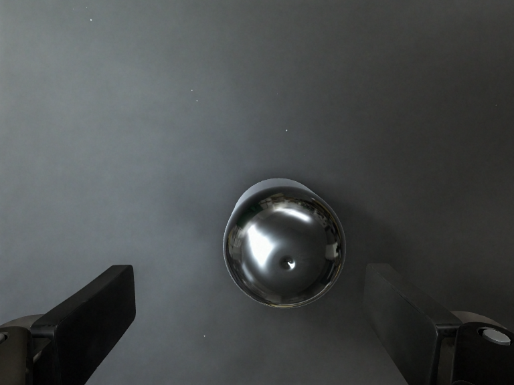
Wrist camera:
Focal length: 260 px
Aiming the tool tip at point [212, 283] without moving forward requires 2.4cm left and 2.3cm down.
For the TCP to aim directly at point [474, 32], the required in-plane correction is 11.1cm right and 11.2cm up.
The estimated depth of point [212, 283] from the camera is 15.1cm.
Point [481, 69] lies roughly 15.4cm from the fingertips.
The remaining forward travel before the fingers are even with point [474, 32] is 3.5cm.
